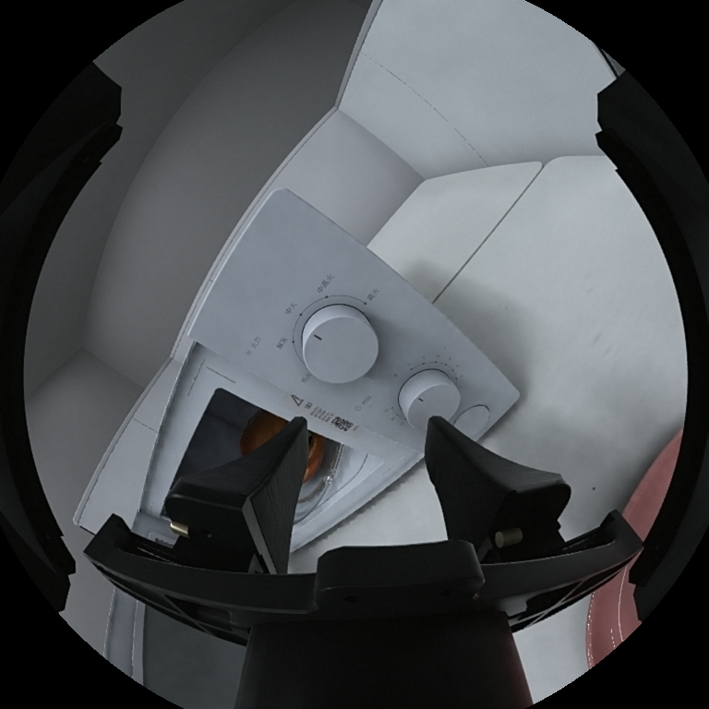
> Say which is more distant from the camera: point [576, 212] or point [271, 520]. Answer in a sentence.
Ranking point [576, 212] and point [271, 520] by depth, the farther comes out as point [576, 212].
> Say which is more distant from the camera: point [378, 316] or point [291, 643]. Answer in a sentence.
Ranking point [378, 316] and point [291, 643] by depth, the farther comes out as point [378, 316].
> Say which is more distant from the camera: point [390, 601] or point [562, 197]. Answer in a sentence.
Ranking point [390, 601] and point [562, 197] by depth, the farther comes out as point [562, 197].
> Is it more than 1600 mm from the camera to point [172, 375]? Reply YES or NO.
NO
> Estimate the true distance between point [291, 643] and point [390, 601]. [millimeters] Answer in a sentence.
The actual distance between point [291, 643] and point [390, 601] is close to 19 mm.
> how far is point [378, 316] from point [172, 375] in real life
[millimeters] Answer in a sentence.
The estimated distance from point [378, 316] to point [172, 375] is 1138 mm.
